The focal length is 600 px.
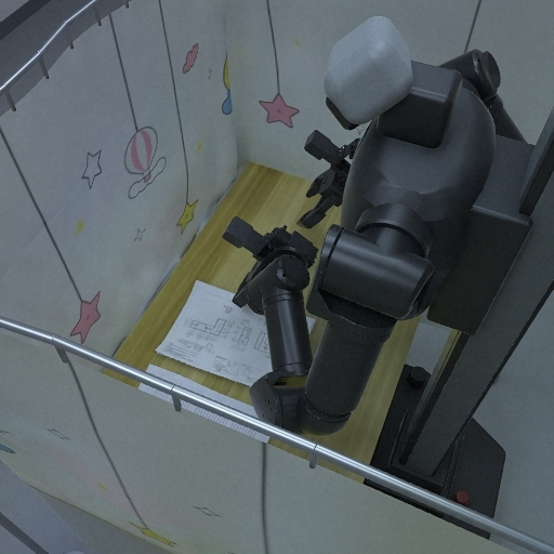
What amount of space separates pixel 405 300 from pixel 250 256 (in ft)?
2.669

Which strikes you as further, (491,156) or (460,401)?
(460,401)

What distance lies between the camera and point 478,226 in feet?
2.721

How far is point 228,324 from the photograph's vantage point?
1.371 meters

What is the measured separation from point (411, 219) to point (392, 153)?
11.0cm

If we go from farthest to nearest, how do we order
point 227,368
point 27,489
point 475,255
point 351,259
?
point 27,489
point 227,368
point 475,255
point 351,259

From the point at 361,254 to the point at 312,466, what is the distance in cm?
32.0

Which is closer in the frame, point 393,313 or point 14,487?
point 393,313

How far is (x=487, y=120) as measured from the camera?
883 millimetres

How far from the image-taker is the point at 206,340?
1.343 meters

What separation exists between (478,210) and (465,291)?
6.65 inches

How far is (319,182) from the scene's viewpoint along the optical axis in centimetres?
142.7

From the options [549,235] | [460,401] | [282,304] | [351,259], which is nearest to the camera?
[351,259]

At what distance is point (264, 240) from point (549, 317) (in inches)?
62.08

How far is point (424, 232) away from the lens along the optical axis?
2.553ft

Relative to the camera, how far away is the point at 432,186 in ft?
2.570

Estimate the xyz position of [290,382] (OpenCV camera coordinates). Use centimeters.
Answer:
(2.3, 18.1, 102.2)

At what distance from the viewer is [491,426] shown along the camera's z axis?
2026 millimetres

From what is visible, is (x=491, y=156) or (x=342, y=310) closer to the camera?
(x=342, y=310)

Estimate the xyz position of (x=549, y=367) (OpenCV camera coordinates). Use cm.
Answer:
(99.2, 32.9, 217.0)

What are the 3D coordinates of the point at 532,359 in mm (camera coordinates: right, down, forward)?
(941, 304, 2189)

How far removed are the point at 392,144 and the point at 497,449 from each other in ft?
3.834

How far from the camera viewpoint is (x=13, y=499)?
1.856 meters
